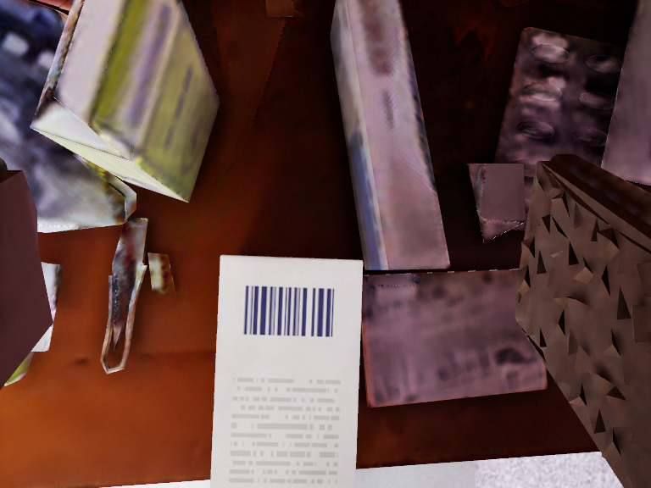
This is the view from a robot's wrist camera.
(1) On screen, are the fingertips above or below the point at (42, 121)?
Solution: The fingertips appear below the point at (42, 121) in the image.
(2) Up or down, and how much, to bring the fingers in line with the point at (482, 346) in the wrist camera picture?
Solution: You need 0.106 m down.
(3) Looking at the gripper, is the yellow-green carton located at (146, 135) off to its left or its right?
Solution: From what I can see, left.
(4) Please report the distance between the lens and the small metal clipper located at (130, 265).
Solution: I'd estimate 0.250 m.
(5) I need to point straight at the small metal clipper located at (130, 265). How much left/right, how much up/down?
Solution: That's 0.073 m left and 0.070 m down.
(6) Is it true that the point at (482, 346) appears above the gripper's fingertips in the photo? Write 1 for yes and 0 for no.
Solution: 0.
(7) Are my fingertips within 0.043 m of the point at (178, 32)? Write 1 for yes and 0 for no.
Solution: 0
